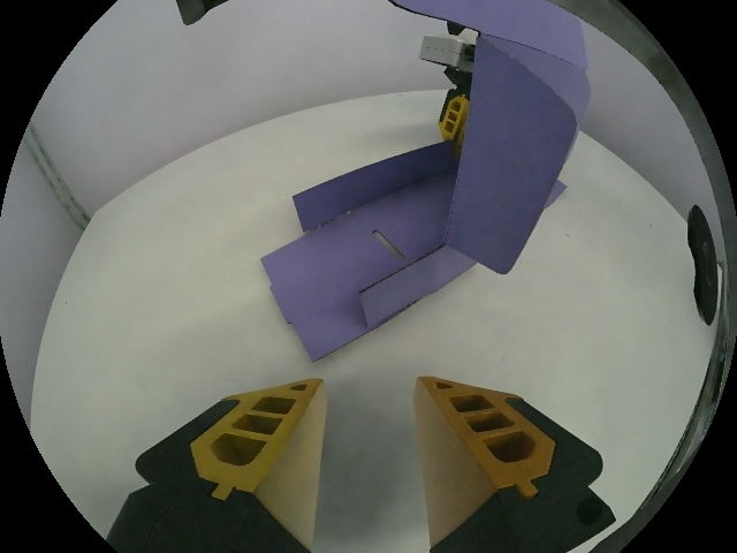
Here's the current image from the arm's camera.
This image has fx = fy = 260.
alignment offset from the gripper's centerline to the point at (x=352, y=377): 1.0 cm left, then 2.8 cm down
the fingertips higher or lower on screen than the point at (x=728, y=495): Higher
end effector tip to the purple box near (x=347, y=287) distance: 8.6 cm
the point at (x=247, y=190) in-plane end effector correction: 14.0 cm left, then 7.5 cm up
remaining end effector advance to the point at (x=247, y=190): 20.7 cm
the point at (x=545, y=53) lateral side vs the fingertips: Right
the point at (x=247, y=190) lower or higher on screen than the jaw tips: Higher
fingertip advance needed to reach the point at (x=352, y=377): 3.8 cm
